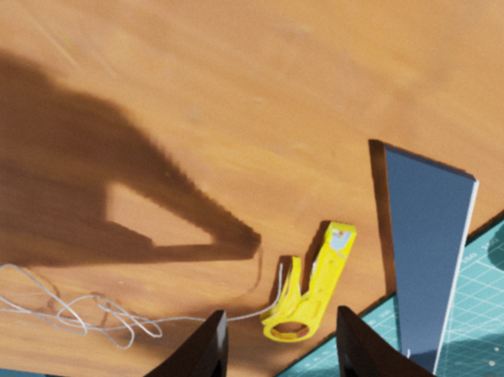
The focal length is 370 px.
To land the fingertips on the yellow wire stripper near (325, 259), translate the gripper 1.7cm right, 0.7cm up and 2.6cm forward.
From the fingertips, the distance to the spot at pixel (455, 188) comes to 6.8cm.
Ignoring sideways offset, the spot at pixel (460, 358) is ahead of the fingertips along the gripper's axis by 6.6cm.
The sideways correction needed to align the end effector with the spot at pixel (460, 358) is 10.7cm right.
